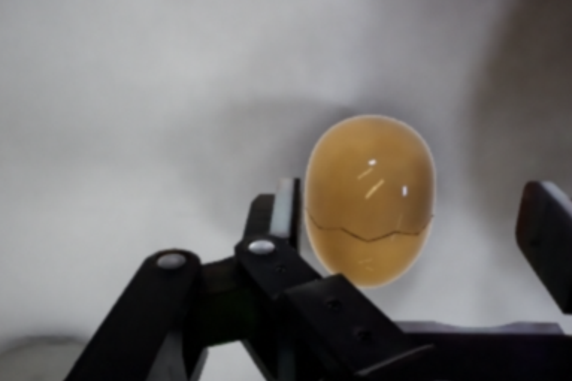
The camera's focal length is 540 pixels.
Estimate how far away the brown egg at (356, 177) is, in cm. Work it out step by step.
Real size ≈ 4.2 cm
Edge pixels: (306, 177), (435, 177)
Size in pixels = 435 - 306 = 129 px
Depth = focal length * real size / size in pixels = 540 * 4.2 / 129 = 17.6 cm
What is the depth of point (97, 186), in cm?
20.4
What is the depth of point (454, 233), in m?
0.220
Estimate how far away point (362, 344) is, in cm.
8.2
